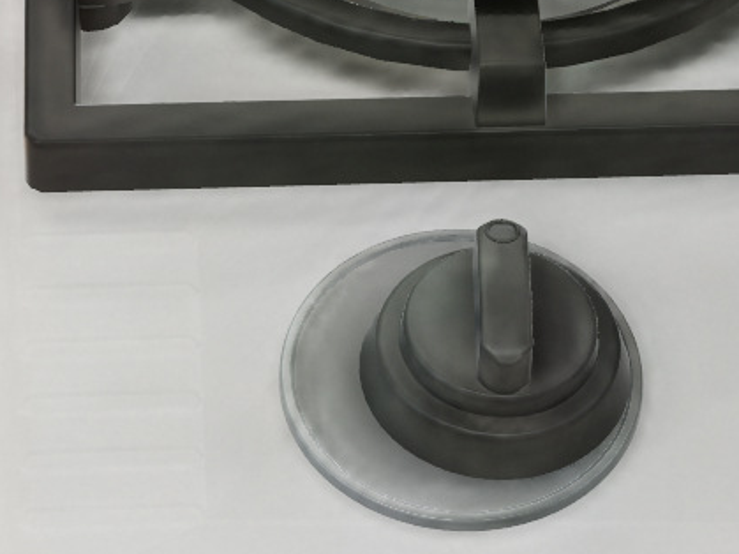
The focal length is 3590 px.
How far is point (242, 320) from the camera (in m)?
0.493
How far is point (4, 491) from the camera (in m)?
0.473
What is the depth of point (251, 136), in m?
0.500
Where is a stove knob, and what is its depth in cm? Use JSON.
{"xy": [547, 381], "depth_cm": 47.3}
